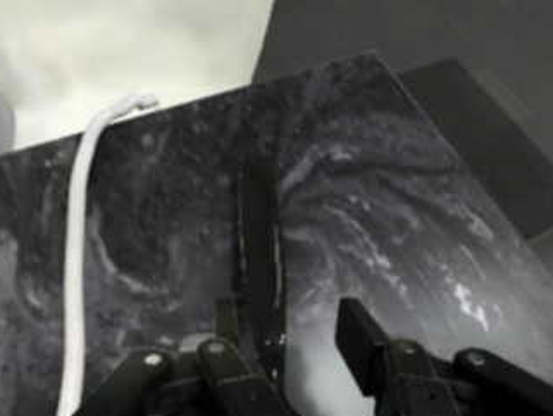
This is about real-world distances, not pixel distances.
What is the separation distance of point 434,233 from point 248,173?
4.52 inches

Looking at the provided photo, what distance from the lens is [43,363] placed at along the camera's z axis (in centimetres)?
17.4

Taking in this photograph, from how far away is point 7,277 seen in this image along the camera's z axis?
19.5 cm

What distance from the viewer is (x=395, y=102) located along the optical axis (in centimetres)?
31.2

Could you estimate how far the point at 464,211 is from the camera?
0.267 m

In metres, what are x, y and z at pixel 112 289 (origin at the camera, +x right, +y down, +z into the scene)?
(-0.089, 0.045, 0.201)

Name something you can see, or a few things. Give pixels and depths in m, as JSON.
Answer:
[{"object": "black spoon", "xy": [262, 294], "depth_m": 0.192}, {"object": "thick white power cable", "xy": [71, 256], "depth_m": 0.182}]

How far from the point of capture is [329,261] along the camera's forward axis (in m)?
0.232

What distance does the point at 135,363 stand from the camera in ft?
0.335

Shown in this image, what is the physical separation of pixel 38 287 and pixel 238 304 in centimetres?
10.6

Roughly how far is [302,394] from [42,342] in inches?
5.16

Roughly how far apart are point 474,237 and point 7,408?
0.266 metres

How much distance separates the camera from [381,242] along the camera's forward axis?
245 millimetres

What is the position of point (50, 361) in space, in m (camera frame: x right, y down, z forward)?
(-0.112, 0.076, 0.175)

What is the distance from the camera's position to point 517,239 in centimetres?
26.2
